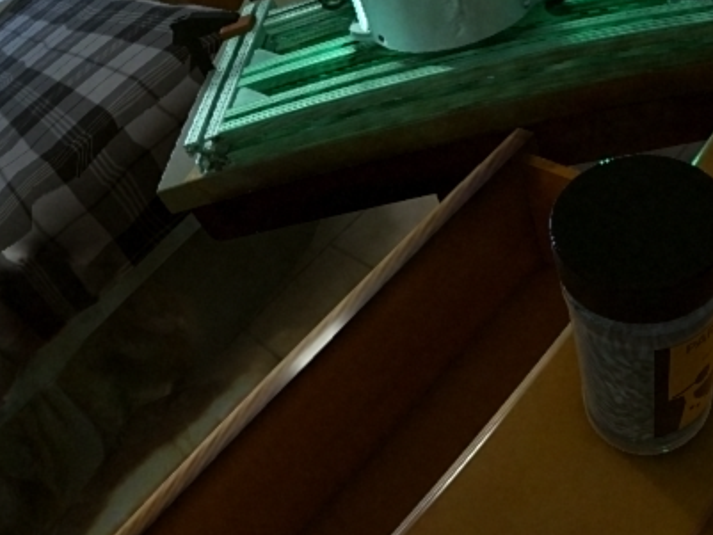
The z-distance from the camera to the spot at (x=191, y=299) is 1.42 metres.
The estimated depth of the spot at (x=710, y=77) from the camera is 0.47 metres.
The depth gap between the spot at (x=528, y=422) and the farther spot at (x=132, y=223) is 0.98 metres.
The Euclidean distance from the spot at (x=528, y=422) to the spot at (x=162, y=315) measures 1.26 metres.
The spot at (x=139, y=448) lies at roughly 1.47 metres from the camera.
